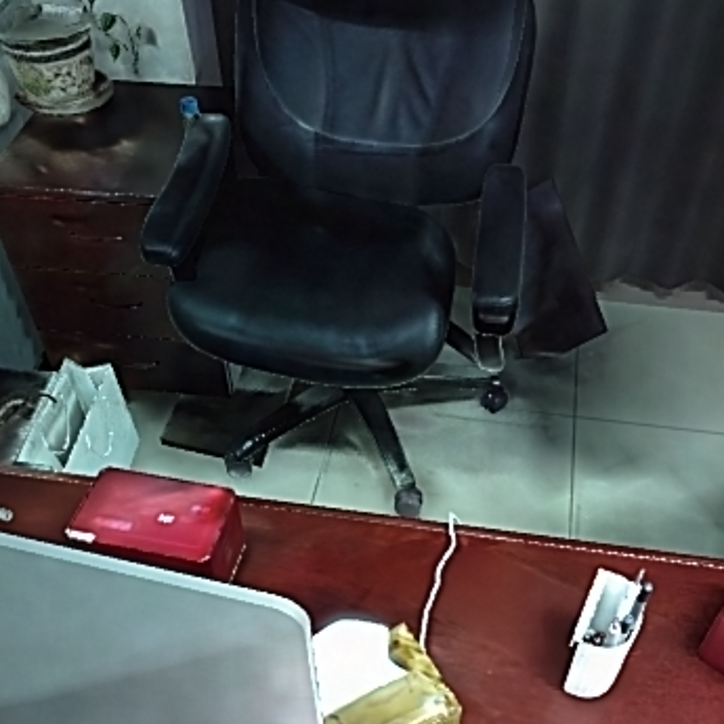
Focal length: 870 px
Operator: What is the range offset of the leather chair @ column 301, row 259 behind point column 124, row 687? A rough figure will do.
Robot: The leather chair @ column 301, row 259 is 1.4 metres farther back.
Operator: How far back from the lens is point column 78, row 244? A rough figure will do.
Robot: Roughly 1.8 metres from the viewpoint.
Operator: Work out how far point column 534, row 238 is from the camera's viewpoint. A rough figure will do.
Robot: 2.1 metres, roughly.
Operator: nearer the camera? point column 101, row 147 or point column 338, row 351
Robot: Point column 338, row 351 is closest.
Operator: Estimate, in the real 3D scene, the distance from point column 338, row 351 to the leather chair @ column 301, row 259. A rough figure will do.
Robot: I'd say 0.2 metres.
